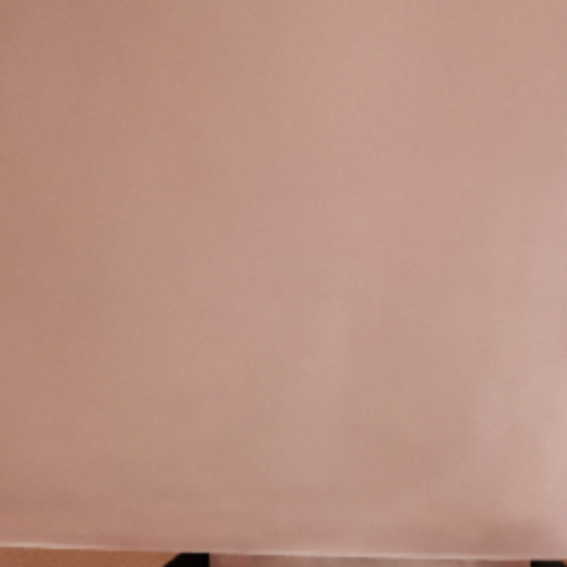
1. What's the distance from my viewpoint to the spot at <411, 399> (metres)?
0.069
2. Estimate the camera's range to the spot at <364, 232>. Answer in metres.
0.068
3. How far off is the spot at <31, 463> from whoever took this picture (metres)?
0.078
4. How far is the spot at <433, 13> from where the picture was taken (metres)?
0.065
